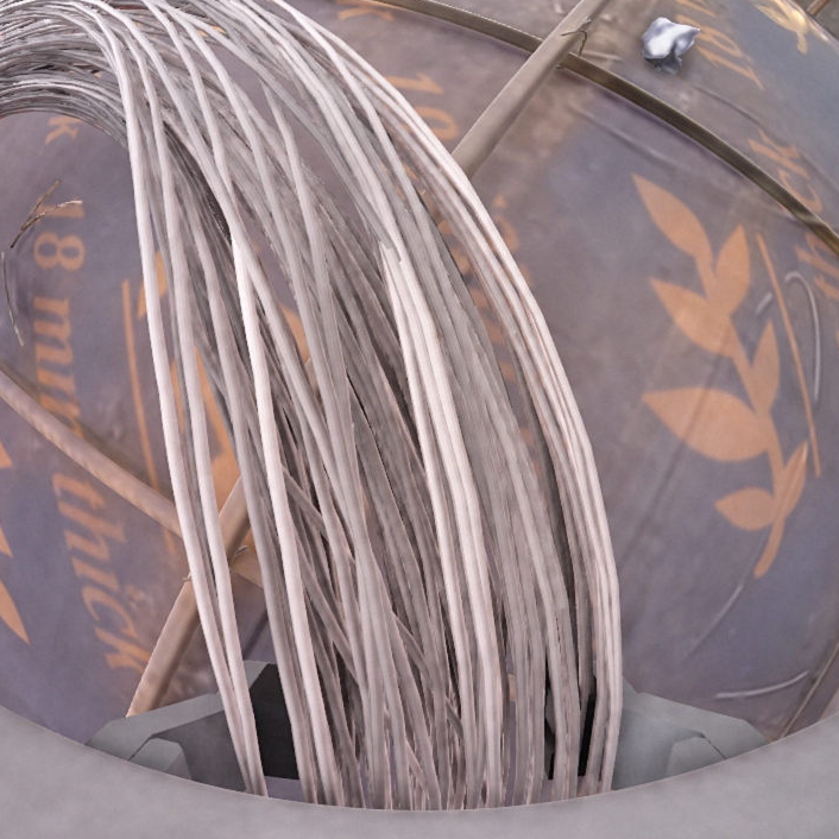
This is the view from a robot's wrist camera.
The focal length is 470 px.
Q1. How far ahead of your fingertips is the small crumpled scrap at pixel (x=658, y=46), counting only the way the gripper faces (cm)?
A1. 6.6

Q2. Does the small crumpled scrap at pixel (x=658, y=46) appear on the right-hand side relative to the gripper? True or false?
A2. true

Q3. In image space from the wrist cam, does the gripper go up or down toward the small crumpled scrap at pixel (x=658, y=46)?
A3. up

